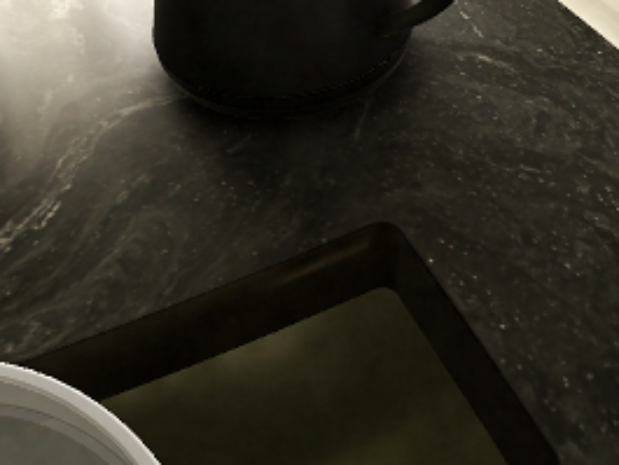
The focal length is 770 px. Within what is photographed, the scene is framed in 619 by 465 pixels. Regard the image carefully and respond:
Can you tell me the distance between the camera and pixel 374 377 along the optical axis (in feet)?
2.119

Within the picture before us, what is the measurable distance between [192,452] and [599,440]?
404mm

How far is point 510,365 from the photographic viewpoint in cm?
29.8

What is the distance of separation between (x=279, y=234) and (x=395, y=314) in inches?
10.17

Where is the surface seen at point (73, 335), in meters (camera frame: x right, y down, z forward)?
(-0.102, 0.046, 0.322)

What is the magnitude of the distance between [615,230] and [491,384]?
9.3cm

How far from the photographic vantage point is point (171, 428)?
56.9 centimetres

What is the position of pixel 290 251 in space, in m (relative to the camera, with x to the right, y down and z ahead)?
(-0.008, 0.008, 0.344)

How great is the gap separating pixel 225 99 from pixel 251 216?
0.223 feet

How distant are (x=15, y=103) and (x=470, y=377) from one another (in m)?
0.298

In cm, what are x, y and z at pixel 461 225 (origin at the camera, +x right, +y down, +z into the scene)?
(6.9, -0.3, 34.5)

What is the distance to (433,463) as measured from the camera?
2.717 ft

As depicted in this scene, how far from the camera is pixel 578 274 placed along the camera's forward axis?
0.322m

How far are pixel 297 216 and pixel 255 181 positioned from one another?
0.103 ft

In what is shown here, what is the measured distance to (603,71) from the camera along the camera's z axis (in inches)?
15.92

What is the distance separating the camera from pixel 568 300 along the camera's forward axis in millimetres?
315

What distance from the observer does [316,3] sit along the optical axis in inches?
13.93

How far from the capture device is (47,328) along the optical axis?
32.5 cm
